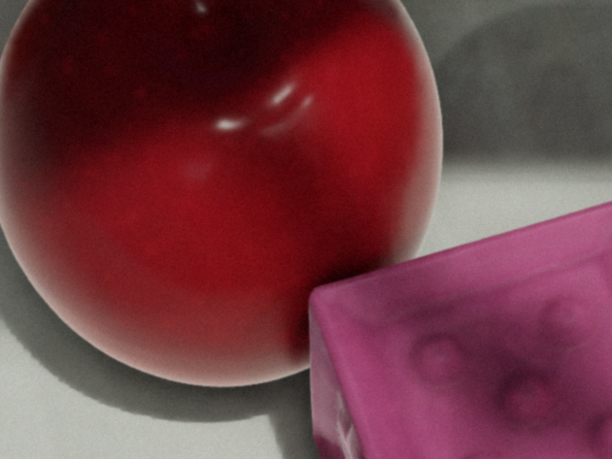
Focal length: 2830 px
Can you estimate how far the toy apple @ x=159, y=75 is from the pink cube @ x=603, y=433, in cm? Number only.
8.6
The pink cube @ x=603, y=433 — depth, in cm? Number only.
41.9
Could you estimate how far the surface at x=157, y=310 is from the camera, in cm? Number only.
44.1
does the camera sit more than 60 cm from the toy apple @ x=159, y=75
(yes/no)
no
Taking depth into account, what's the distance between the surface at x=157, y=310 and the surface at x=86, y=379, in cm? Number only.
4.6
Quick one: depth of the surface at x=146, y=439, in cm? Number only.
47.7
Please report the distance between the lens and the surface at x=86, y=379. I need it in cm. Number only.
48.3
